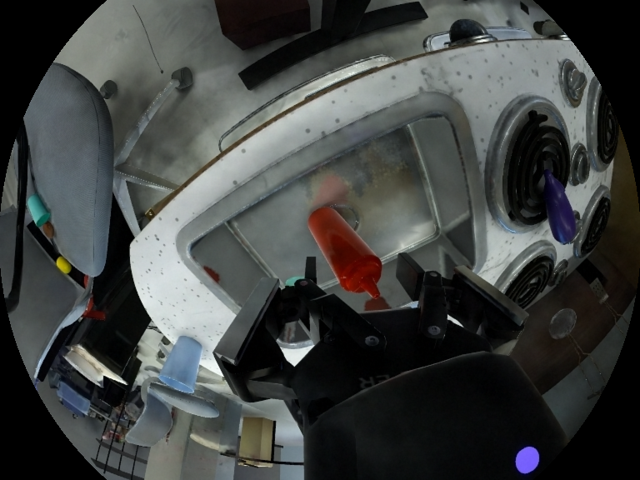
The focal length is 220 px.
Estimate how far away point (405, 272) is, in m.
0.149
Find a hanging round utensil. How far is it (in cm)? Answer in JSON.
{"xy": [557, 317], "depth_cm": 16.1}
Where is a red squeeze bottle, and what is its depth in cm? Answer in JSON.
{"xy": [355, 277], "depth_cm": 14.8}
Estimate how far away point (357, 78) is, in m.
0.105
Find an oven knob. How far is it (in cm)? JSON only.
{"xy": [457, 32], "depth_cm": 11.3}
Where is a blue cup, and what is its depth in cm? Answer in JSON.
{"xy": [177, 371], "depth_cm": 18.8}
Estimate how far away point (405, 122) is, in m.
0.116
